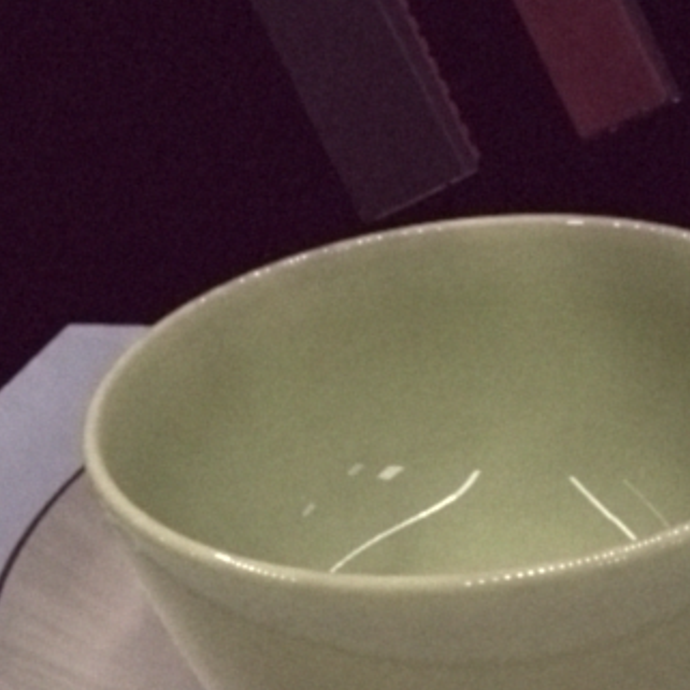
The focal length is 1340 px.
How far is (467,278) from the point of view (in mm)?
279

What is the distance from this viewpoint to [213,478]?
0.857ft

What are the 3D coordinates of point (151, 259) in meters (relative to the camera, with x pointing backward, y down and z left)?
(-1.439, -0.093, 0.210)

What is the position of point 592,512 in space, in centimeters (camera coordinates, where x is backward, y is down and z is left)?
(-27.4, 3.2, -4.7)

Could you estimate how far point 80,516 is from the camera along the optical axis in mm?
291

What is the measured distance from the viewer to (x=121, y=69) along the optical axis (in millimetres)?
1314

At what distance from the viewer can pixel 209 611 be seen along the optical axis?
191 millimetres

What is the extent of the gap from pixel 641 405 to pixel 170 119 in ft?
3.69

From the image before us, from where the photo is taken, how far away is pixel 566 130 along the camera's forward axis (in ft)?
4.12

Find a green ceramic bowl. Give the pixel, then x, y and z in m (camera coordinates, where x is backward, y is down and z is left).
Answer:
(540, 433), at (-0.282, 0.017, -0.039)

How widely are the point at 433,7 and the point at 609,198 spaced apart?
0.815 feet

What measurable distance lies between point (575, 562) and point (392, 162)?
84mm

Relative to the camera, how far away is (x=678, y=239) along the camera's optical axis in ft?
0.83

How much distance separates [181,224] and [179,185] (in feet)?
0.15

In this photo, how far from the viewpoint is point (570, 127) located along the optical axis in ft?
4.10
